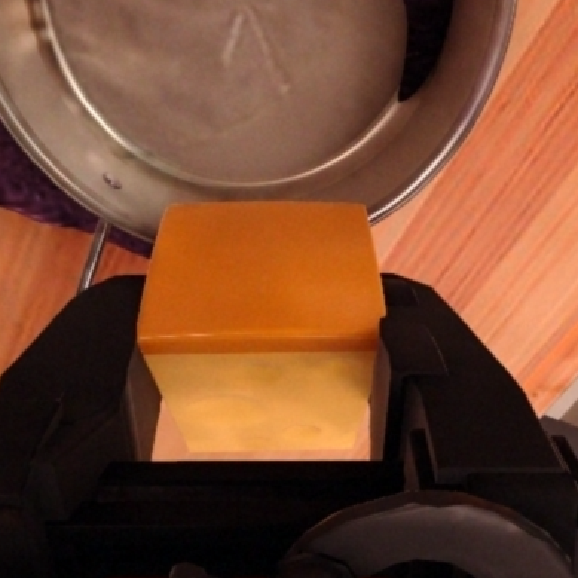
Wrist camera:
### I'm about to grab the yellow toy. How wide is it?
~1.4 inches

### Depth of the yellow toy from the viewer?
~3.7 inches

